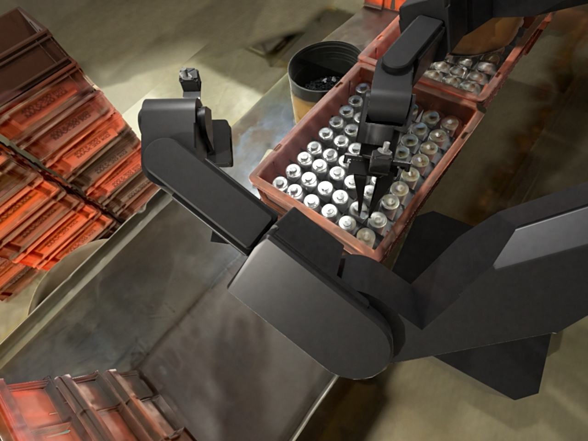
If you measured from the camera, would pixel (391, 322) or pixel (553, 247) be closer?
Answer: pixel (553, 247)
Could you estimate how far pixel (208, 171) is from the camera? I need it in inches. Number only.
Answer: 11.3
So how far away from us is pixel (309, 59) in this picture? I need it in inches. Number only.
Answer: 34.2
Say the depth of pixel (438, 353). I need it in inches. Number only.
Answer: 10.2
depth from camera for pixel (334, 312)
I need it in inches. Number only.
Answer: 10.0
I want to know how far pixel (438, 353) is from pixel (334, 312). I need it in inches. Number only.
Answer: 4.2
